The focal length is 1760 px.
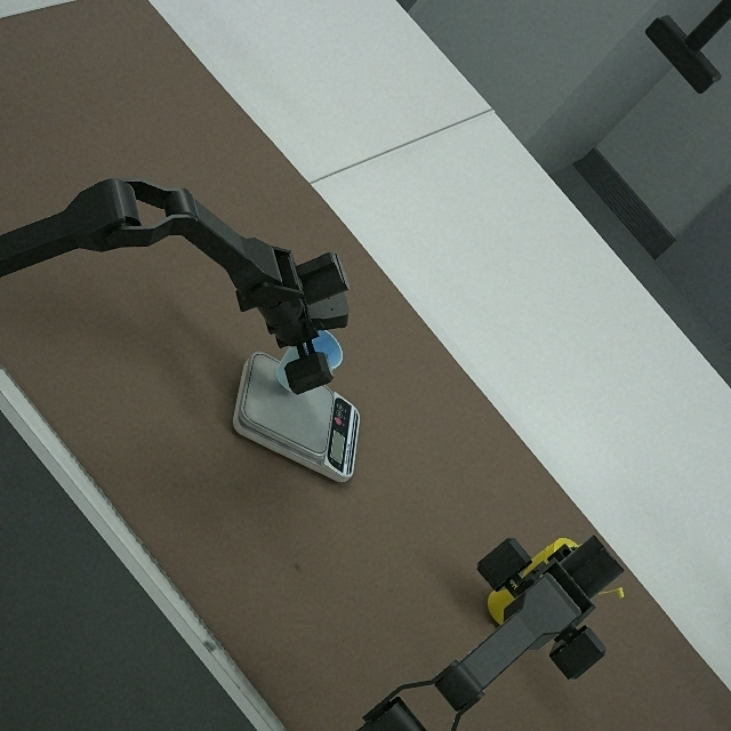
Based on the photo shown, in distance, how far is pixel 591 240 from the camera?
11.218ft

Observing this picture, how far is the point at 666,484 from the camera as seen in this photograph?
10.121 ft

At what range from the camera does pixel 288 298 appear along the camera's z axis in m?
2.377

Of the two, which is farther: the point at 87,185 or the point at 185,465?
the point at 87,185

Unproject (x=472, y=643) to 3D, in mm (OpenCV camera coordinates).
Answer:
(157, 408, 2580)

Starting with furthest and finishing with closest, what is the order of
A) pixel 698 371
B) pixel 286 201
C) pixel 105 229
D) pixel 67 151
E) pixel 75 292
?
pixel 698 371 > pixel 286 201 > pixel 67 151 > pixel 75 292 > pixel 105 229

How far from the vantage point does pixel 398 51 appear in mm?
3435

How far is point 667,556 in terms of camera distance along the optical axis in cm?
296.6

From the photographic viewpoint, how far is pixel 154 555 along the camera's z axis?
2334 mm

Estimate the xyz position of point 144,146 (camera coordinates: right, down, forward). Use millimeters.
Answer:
(-355, -352, 2825)

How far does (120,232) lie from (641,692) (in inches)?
44.79

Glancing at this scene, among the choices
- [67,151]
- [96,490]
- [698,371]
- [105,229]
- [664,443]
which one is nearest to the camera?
[105,229]

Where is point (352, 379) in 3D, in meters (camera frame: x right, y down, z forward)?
(-0.021, 0.023, 2.774)

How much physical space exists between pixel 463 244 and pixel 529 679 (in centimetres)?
88.7

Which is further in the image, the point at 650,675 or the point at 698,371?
the point at 698,371

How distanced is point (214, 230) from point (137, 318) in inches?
14.82

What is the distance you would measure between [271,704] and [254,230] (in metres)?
0.865

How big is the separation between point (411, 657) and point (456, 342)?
0.676m

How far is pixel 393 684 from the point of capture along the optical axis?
2443mm

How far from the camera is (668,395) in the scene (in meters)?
3.253

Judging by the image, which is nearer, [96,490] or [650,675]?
[96,490]

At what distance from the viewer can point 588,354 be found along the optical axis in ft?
10.453

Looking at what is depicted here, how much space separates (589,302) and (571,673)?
124.5cm
